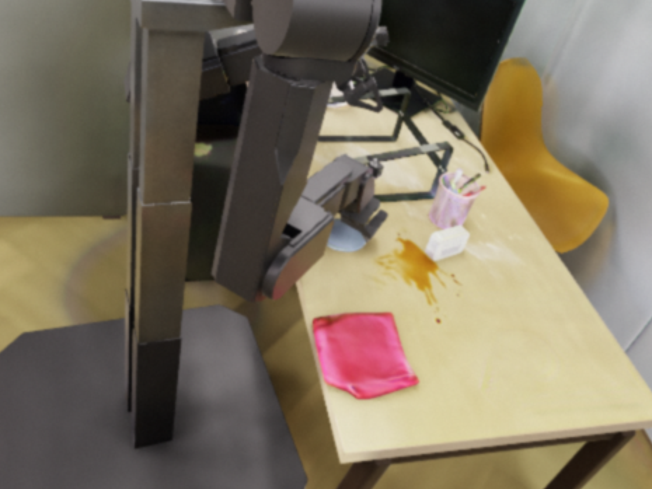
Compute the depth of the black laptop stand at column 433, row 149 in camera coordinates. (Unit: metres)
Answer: 1.35
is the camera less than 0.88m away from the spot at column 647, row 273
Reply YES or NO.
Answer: NO.
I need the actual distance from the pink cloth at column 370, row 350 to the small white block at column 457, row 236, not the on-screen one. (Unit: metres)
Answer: 0.34
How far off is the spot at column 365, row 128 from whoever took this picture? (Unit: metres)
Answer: 1.63
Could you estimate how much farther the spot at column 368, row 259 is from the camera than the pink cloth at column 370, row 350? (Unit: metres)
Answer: 0.18
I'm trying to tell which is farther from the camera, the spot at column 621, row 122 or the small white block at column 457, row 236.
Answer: spot at column 621, row 122
